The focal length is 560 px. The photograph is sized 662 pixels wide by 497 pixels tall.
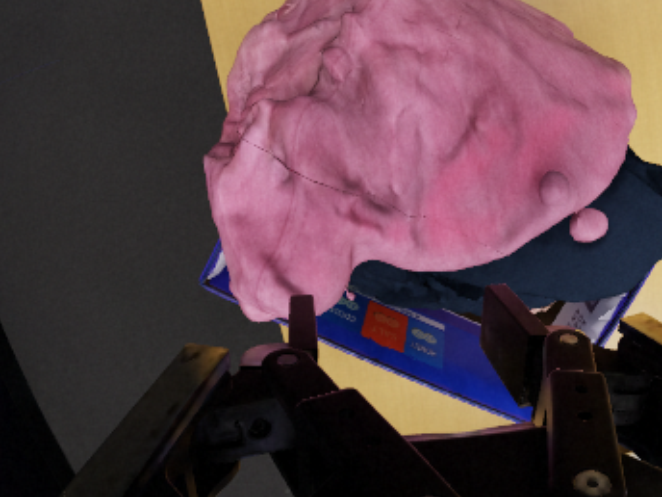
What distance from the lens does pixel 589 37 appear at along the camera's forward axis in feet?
1.489

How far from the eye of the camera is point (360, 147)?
216 millimetres

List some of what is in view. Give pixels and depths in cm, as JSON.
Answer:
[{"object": "pink cloth", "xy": [387, 51], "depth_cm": 21.2}]

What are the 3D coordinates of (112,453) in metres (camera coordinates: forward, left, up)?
(0.084, 0.036, -0.035)

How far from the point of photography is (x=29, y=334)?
1746 mm

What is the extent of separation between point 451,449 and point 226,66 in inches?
19.57

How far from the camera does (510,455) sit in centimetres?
9.2

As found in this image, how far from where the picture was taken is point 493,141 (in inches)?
8.68

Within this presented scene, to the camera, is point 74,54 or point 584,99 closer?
point 584,99

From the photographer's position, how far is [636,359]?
117mm

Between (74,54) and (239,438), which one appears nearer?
(239,438)

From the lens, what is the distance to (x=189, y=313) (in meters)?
1.569

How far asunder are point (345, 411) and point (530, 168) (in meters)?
0.154

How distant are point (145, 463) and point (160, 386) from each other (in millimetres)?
24

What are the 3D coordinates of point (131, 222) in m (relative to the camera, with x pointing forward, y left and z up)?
(1.486, 0.557, 0.069)

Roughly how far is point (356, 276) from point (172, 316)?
1396 millimetres

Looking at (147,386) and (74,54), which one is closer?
(74,54)

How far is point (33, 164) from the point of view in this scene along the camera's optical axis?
4.833 feet
